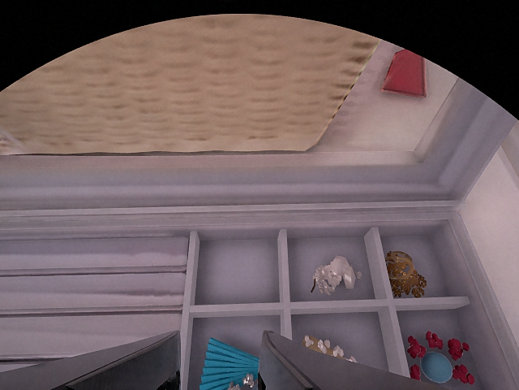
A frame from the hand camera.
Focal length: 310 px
What move in the plane normal to the approach direction makes the tool tip face the white flower earring @ (x=339, y=264) head-on?
You'd go 6.4 centimetres to the right and 0.1 centimetres up.
Is the gap between the fingertips and the point at (x=231, y=309) smaller than 17 centimetres? Reply YES or NO.
YES
Where does the point at (x=423, y=243) sit laterally compared with the fingertips?
About 12.4 centimetres to the right, I think.
